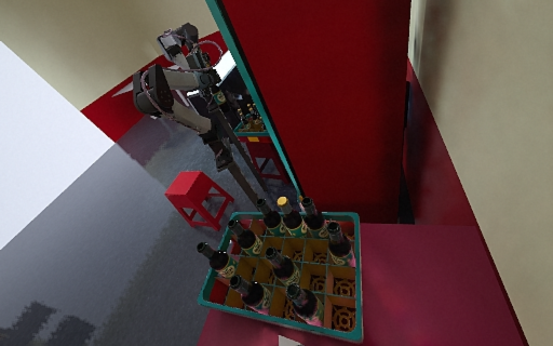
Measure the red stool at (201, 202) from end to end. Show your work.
Physical size ≈ 50.4 cm
Endpoints: (174, 180), (220, 218)
Size in the image = √((220 − 174)² + (218 − 180)²) = 60 px
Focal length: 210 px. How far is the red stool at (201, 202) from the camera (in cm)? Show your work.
Distance from the camera = focal length × physical size / size in the image = 210 × 50.4 / 60 = 176.4 cm
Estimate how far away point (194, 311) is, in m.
1.467
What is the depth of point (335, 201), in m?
1.312
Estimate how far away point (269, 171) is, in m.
2.193
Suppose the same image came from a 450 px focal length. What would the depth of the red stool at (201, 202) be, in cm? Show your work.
Distance from the camera = focal length × physical size / size in the image = 450 × 50.4 / 60 = 378.0 cm
